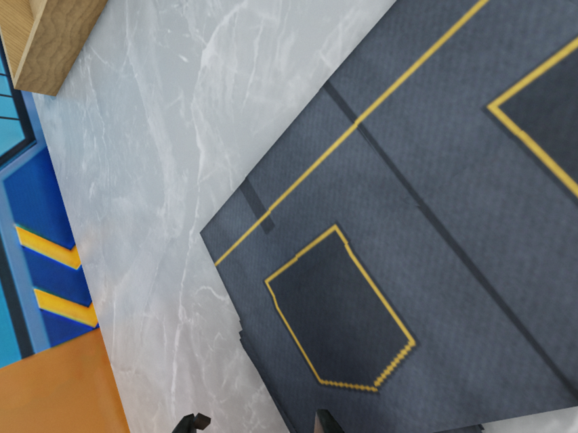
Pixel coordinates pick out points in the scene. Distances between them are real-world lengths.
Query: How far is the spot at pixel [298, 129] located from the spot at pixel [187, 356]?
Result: about 224 mm
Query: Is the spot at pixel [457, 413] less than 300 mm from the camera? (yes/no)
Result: yes
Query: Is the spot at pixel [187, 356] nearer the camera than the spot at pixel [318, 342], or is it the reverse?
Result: the spot at pixel [318, 342]
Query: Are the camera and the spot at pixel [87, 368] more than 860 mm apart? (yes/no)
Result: no
